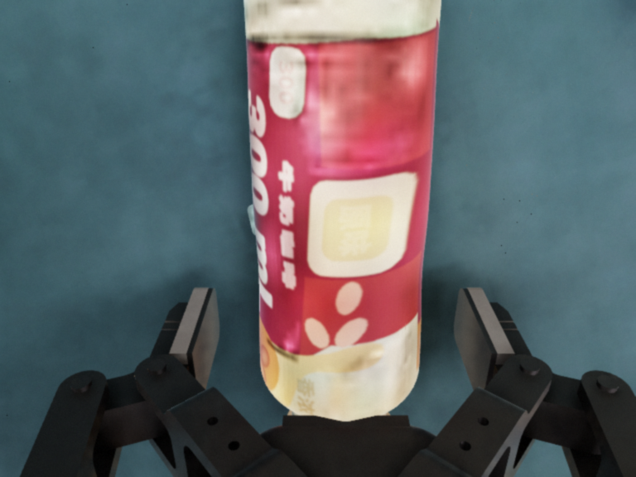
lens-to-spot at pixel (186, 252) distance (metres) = 0.20
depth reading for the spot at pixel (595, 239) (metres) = 0.20
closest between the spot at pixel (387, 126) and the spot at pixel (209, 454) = spot at pixel (209, 454)
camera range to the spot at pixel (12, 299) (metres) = 0.21
